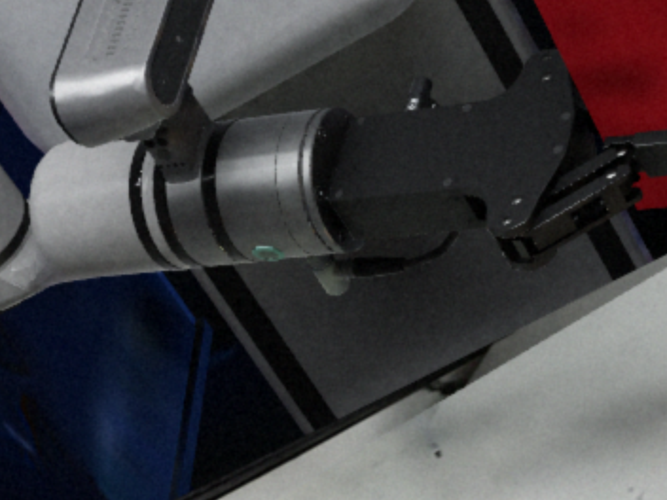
Depth to pixel x=567, y=404, please.
40.9 inches.

quick check: pixel x=360, y=178 or pixel x=522, y=40 closer to cam?
Closer: pixel x=360, y=178

distance camera pixel x=353, y=237
I'd estimate 34.7 inches.

Need depth of pixel x=249, y=53 from the camera.
About 39.9 inches from the camera.

How distant is pixel x=364, y=57 from pixel x=353, y=237?
Just about 13.8 inches.

Estimate the camera's range to pixel x=476, y=67.
Close to 48.4 inches.

Depth to pixel x=364, y=57, please.
The depth is 48.0 inches.

